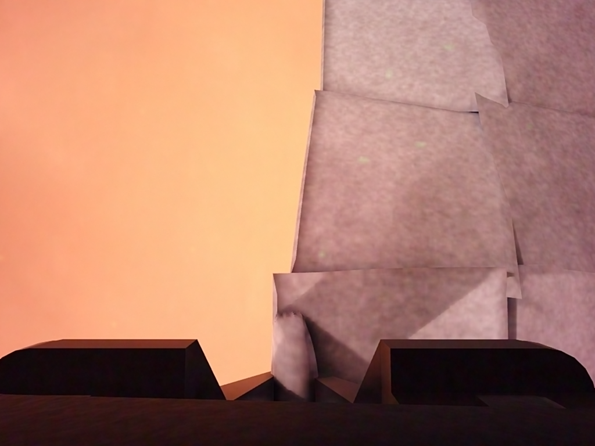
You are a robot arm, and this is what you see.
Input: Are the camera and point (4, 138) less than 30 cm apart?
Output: No.
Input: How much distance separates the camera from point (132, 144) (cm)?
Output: The photo places point (132, 144) at a depth of 52.1 cm.
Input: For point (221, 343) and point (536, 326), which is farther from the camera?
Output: Checking point (221, 343) against point (536, 326), the farther from the camera turns out to be point (221, 343).
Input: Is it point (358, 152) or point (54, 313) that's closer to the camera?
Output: Between point (358, 152) and point (54, 313), the one closer to the camera is point (358, 152).
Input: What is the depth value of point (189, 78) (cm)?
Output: The distance between the lens and point (189, 78) is 55.1 cm.
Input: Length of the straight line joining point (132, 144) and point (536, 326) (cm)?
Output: Between point (132, 144) and point (536, 326), the distance is 51.9 cm.
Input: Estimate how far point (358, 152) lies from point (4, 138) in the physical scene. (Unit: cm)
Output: The segment joining point (4, 138) and point (358, 152) has a length of 51.9 cm.
